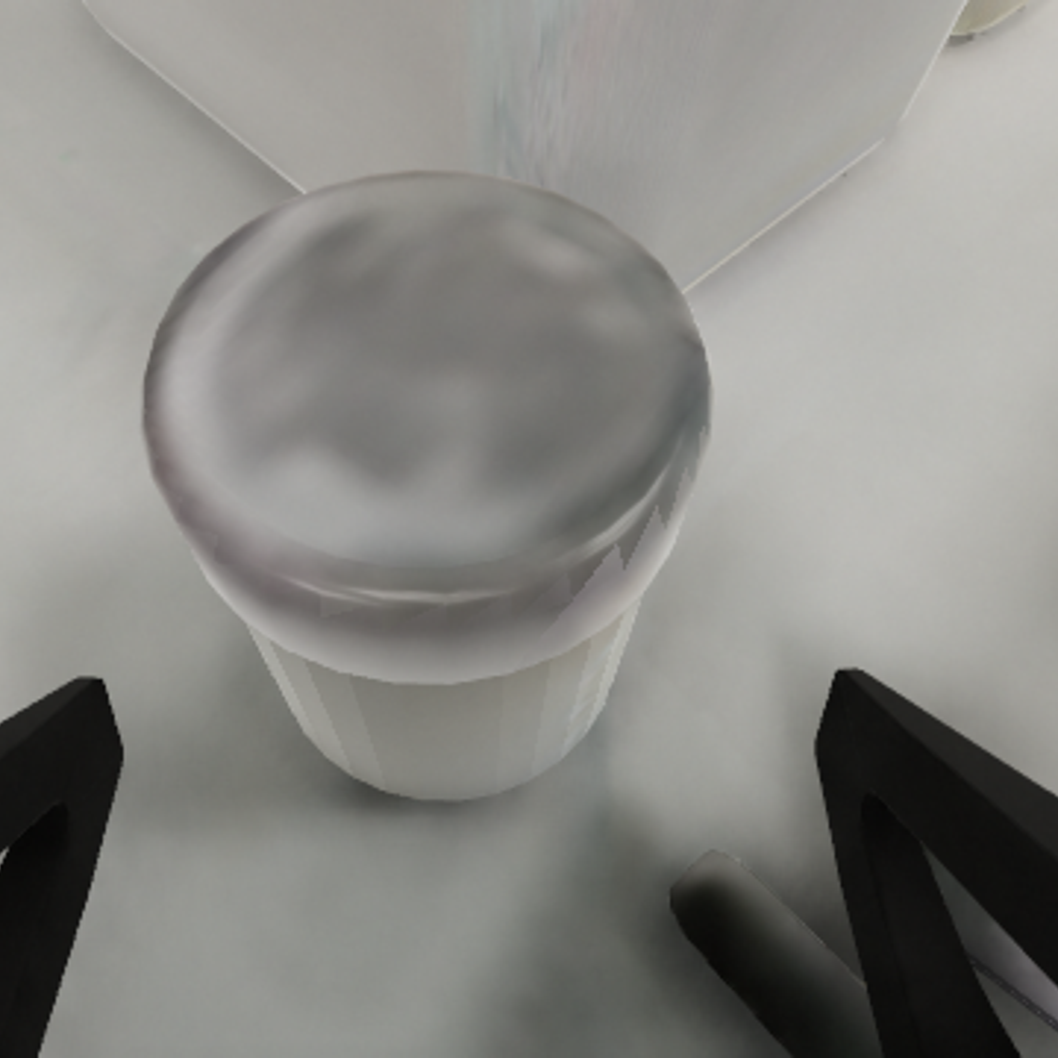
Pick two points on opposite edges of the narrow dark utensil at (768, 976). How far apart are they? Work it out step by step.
Physical span ≈ 1.4 cm
Edges: (743, 1001), (815, 934)
Apparent span = √((815 − 743)² + (1001 − 934)²) = 98 px
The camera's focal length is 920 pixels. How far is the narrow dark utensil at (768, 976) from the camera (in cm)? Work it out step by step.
Depth = focal length × physical span ÷ apparent span = 920 × 1.4 ÷ 98 = 13.1 cm
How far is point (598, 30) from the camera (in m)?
0.122
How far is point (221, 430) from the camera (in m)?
0.092
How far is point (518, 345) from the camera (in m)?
0.097
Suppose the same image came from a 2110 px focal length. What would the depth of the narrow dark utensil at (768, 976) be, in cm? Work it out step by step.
Depth = focal length × physical span ÷ apparent span = 2110 × 1.4 ÷ 98 = 30.1 cm
